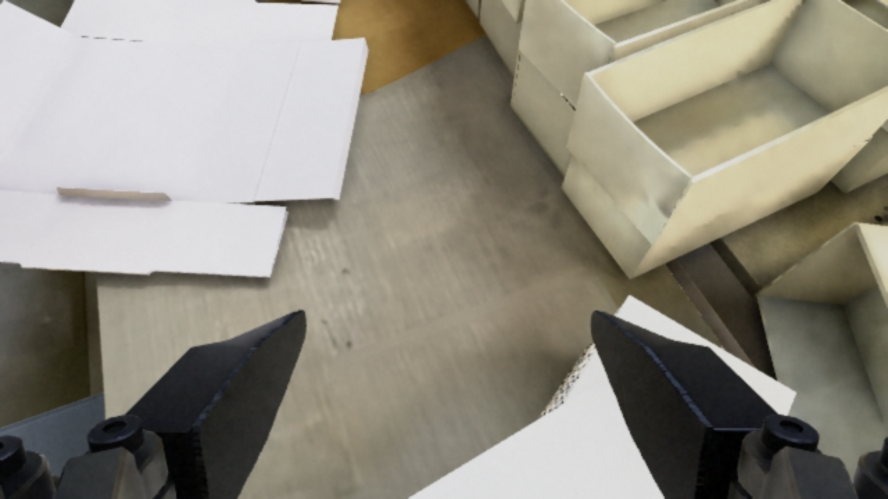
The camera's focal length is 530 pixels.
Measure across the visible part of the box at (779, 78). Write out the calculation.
Actual span: about 17.0 cm
Opposite edges: (589, 174), (883, 27)
Apparent span = sqrt((883 - 589)^2 + (174 - 27)^2) = 329 px
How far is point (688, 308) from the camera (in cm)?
30.8
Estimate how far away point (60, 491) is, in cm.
5.3
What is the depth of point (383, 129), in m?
0.380
